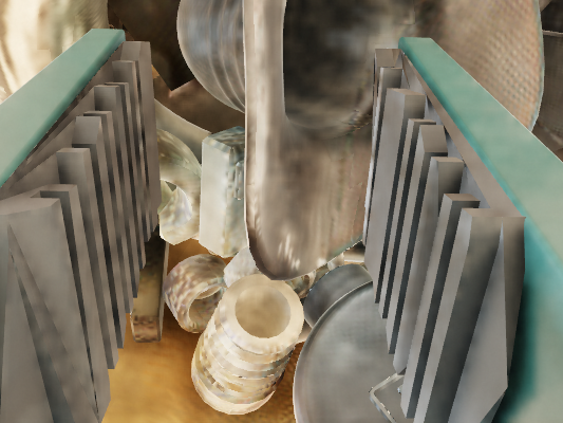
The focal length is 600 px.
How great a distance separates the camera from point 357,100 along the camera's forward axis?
5.23 inches

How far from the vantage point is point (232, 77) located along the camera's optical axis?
117 mm

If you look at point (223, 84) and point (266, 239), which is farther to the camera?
point (223, 84)

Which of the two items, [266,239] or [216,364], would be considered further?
[216,364]

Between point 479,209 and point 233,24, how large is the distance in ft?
0.269

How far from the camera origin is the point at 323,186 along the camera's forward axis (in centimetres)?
11.7

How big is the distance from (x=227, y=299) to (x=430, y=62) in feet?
0.240

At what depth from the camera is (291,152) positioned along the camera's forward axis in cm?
10.6

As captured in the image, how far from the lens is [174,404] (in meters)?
0.151

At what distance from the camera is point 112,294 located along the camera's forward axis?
0.057 meters

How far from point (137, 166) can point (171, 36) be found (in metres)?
0.098

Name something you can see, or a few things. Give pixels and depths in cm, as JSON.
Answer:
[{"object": "cream threaded fitting", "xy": [239, 360], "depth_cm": 12.6}]

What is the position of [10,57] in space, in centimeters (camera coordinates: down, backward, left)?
(-2.9, -11.4, 5.2)

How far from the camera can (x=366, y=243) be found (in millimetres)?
75

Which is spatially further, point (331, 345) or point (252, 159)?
point (331, 345)

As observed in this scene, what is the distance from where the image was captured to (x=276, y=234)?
0.101 metres

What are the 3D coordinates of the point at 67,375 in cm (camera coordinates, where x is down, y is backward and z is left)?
(1.2, -4.5, 1.6)

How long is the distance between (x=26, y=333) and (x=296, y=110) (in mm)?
104
